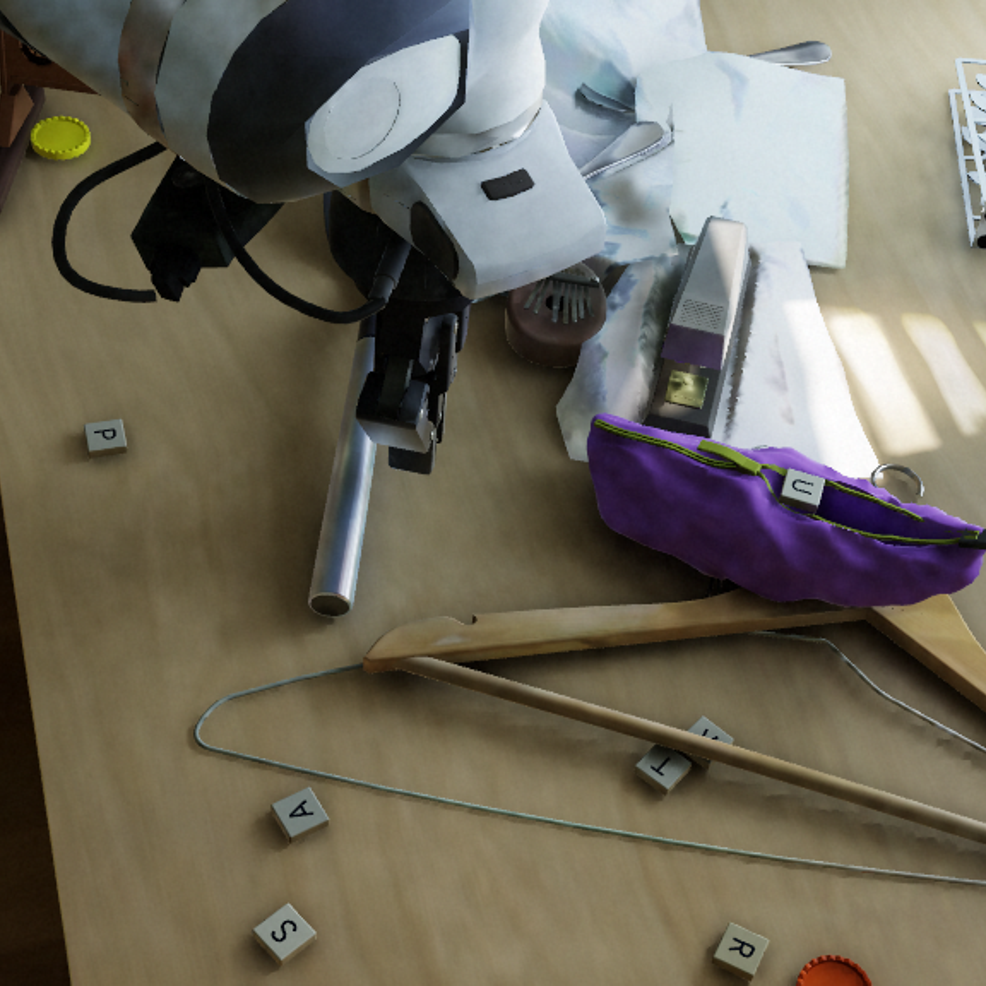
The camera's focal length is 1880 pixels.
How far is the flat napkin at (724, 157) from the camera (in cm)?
116.6
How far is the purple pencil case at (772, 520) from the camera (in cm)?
93.1
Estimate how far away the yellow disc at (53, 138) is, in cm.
106.5
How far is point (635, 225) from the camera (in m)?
1.07
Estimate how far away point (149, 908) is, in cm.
78.7
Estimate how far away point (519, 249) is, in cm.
71.4
